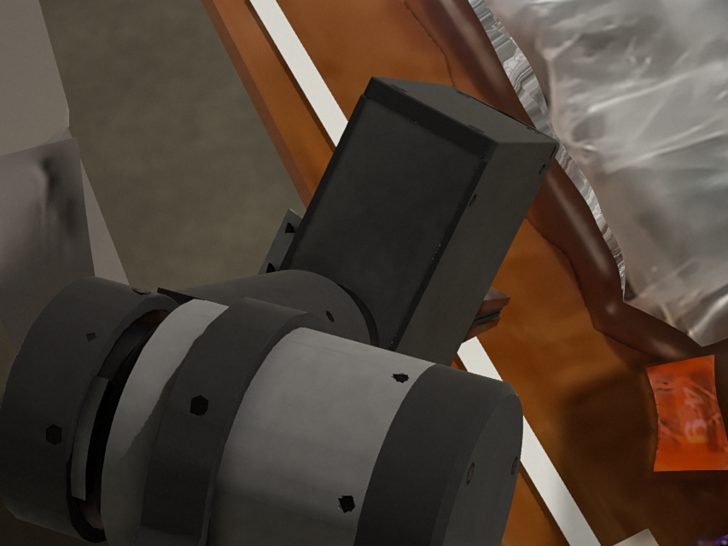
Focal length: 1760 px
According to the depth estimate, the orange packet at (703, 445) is 0.70 m from the camera.
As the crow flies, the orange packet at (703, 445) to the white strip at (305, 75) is 0.24 m.
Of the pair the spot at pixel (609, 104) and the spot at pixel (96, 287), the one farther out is the spot at pixel (609, 104).
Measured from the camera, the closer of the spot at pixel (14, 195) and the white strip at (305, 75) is the white strip at (305, 75).
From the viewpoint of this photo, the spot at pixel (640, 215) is 0.73 m away.
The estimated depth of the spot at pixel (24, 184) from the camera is 1.08 m.
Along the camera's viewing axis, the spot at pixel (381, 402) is 0.35 m out.
